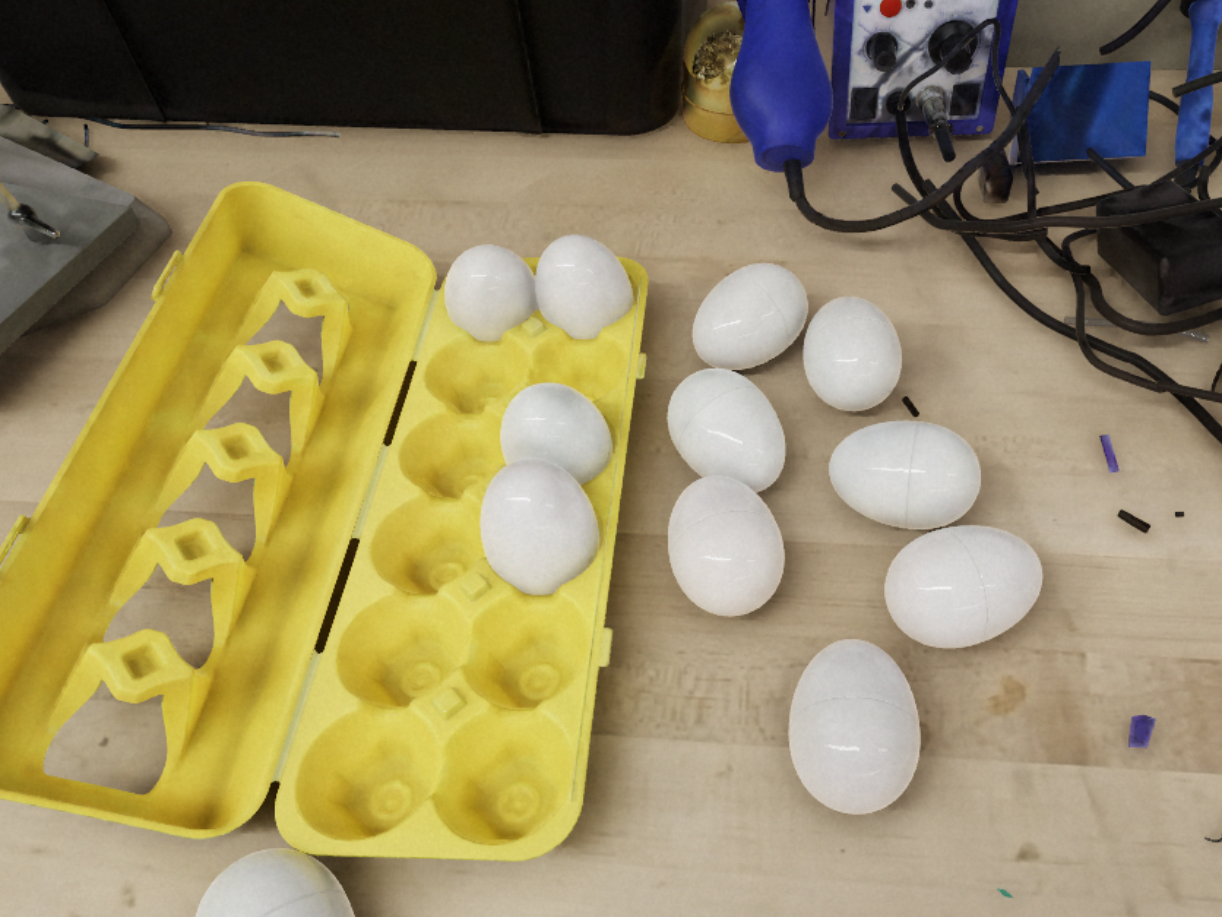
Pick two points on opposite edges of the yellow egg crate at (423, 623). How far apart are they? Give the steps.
Real span: about 20.4 cm
Opposite edges: (54, 478), (609, 582)
Span in the image = sqrt((609 - 54)^2 + (582 - 478)^2) = 565 px
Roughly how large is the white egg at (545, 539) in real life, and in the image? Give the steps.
Real span: about 5.0 cm
Opposite edges: (498, 472), (572, 578)
Span in the image = sqrt((572 - 498)^2 + (578 - 472)^2) = 129 px
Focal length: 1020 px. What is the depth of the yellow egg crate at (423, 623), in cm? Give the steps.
Depth = focal length * real span / span in the image = 1020 * 20.4 / 565 = 36.8 cm
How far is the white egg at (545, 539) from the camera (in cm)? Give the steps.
Depth = focal length * real span / span in the image = 1020 * 5.0 / 129 = 39.5 cm
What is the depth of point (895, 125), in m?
0.610
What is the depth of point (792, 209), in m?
0.585
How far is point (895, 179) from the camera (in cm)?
60.1
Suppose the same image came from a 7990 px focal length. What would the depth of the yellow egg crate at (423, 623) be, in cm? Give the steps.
Depth = focal length * real span / span in the image = 7990 * 20.4 / 565 = 288.5 cm
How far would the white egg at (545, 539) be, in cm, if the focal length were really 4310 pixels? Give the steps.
Depth = focal length * real span / span in the image = 4310 * 5.0 / 129 = 167.1 cm
